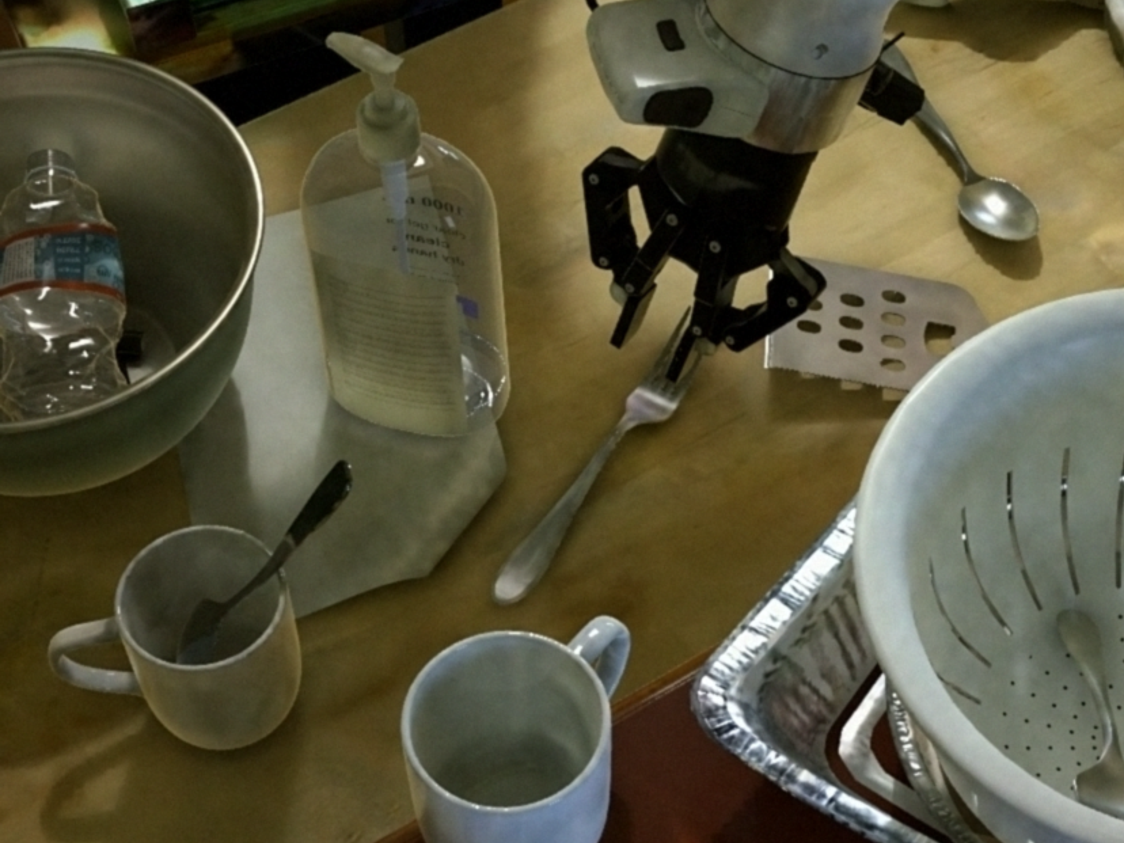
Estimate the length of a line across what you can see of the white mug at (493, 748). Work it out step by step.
Real size: about 8.3 cm
Edge pixels: (402, 736), (610, 764)
Apparent size = sqrt((610 - 402)^2 + (764 - 736)^2) = 210 px
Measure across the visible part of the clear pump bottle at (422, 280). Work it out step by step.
Real size: about 10.0 cm
Edge pixels: (312, 289), (500, 275)
Apparent size = sqrt((500 - 312)^2 + (289 - 275)^2) = 189 px
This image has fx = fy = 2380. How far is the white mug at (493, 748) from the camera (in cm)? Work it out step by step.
Distance from the camera = focal length * real size / apparent size = 2380 * 8.3 / 210 = 94.1 cm
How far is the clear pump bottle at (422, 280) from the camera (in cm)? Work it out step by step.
Distance from the camera = focal length * real size / apparent size = 2380 * 10.0 / 189 = 125.9 cm
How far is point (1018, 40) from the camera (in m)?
1.51
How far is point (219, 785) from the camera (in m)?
1.21
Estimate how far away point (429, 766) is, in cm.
99.6
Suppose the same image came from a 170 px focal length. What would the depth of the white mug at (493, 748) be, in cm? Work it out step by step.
Distance from the camera = focal length * real size / apparent size = 170 * 8.3 / 210 = 6.7 cm
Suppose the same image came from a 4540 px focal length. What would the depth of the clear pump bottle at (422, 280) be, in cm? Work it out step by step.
Distance from the camera = focal length * real size / apparent size = 4540 * 10.0 / 189 = 240.2 cm
